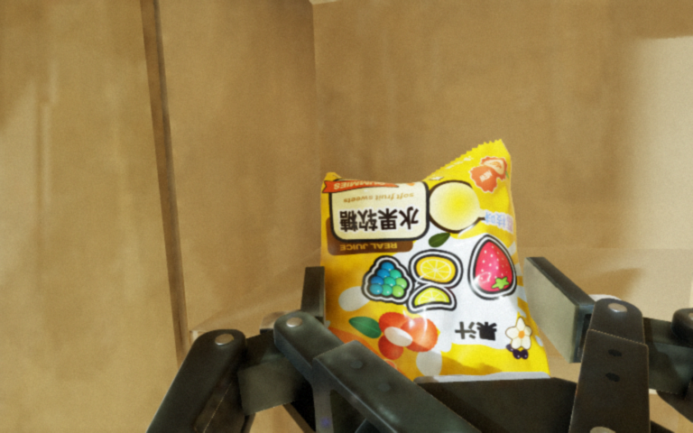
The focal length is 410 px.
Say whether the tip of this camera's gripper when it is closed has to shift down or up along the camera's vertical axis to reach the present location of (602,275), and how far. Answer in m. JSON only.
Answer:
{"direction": "down", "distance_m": 0.028}

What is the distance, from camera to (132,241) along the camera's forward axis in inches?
8.19

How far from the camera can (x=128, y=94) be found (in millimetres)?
206

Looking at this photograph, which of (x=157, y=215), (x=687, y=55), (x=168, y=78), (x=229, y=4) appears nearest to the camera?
(x=157, y=215)

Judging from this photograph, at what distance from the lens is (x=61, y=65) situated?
17.1cm

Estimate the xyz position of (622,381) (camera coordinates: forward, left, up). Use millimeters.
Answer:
(83, -56, -33)

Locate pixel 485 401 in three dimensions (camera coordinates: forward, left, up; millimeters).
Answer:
(88, -30, -40)

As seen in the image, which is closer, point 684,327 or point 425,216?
point 684,327

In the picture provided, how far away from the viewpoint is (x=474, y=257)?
152mm

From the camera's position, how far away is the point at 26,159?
0.157 meters

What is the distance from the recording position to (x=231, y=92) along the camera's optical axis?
0.323 meters

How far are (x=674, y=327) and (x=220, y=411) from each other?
120 millimetres

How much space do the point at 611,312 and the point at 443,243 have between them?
0.057 m

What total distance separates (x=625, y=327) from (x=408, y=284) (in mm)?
70

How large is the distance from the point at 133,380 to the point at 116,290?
0.048 m

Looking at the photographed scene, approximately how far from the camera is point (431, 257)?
15.6 cm

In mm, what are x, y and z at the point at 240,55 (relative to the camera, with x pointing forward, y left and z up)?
(337, 87, 132)

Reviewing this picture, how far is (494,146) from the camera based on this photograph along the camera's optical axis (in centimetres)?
17.4

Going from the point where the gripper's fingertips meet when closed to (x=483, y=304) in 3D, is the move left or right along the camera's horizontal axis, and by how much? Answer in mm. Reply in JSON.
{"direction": "right", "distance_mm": 20}

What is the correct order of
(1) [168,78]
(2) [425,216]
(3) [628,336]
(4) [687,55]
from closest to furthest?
(3) [628,336]
(2) [425,216]
(1) [168,78]
(4) [687,55]

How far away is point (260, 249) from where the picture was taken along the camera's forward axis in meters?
0.370

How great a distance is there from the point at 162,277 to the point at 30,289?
0.075m

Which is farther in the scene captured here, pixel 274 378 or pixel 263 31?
pixel 263 31

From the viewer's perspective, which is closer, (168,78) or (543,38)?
(168,78)

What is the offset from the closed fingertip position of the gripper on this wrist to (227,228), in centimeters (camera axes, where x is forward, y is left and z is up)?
(14.5, 12.1, 1.4)

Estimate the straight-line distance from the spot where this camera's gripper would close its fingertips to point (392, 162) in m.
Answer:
0.354

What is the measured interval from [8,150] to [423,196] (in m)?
0.153
